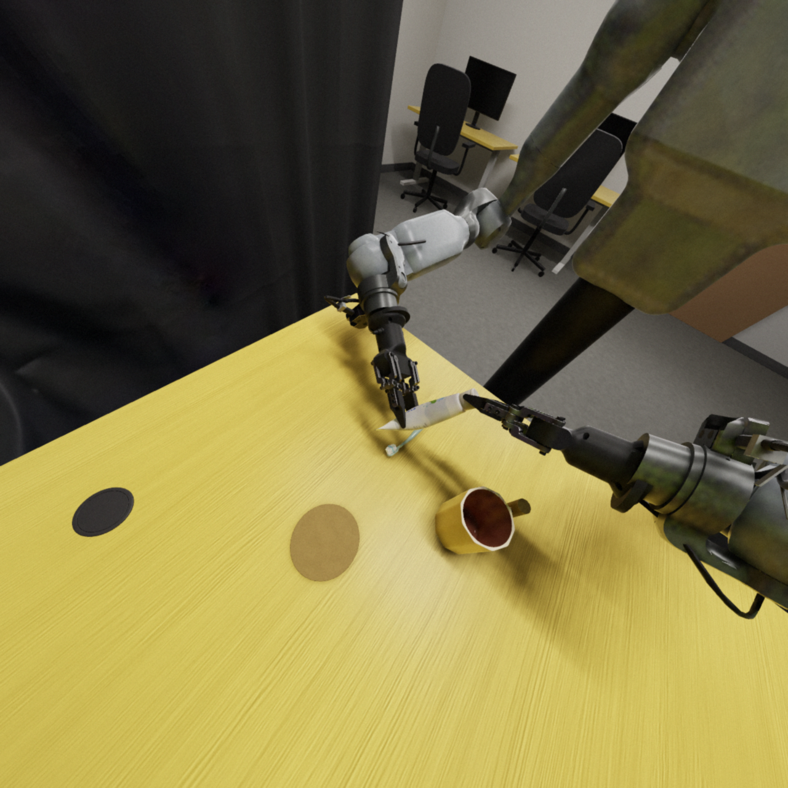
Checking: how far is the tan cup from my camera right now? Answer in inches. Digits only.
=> 17.0
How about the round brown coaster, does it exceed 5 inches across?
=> no
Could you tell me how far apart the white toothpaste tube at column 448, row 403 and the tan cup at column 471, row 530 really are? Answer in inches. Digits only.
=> 9.4
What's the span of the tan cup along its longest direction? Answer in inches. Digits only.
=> 5.2
